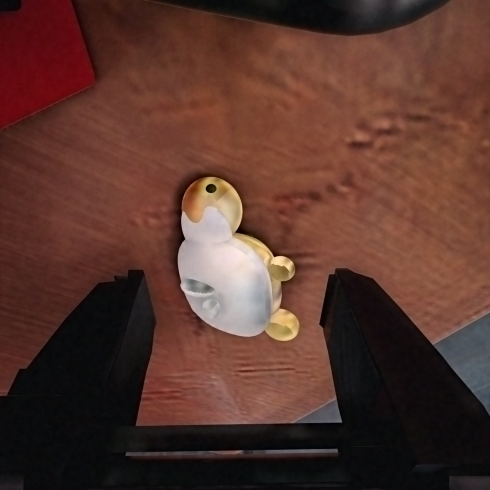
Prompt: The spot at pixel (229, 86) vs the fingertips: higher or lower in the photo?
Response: higher

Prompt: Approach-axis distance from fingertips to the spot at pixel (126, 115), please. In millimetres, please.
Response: 16

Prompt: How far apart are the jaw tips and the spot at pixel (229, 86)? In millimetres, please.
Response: 56

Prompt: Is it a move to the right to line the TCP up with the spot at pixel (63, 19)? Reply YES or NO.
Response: NO

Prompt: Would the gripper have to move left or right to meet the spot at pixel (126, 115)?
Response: left

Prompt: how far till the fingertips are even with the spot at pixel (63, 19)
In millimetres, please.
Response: 9

